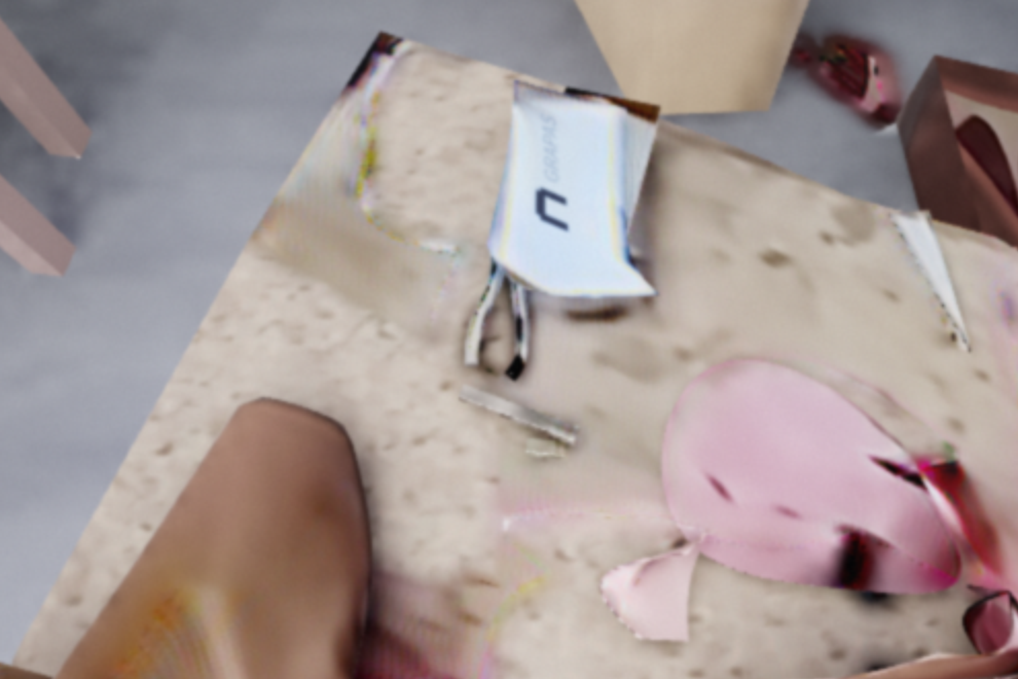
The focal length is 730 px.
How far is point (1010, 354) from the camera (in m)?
0.639
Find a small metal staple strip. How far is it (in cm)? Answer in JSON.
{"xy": [515, 412], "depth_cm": 61.2}
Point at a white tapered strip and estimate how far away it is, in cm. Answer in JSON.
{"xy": [912, 235], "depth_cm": 68.0}
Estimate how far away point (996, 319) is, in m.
0.652
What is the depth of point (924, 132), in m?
1.812
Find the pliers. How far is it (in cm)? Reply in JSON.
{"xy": [492, 280], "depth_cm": 65.4}
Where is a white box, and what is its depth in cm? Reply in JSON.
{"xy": [599, 180], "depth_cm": 65.8}
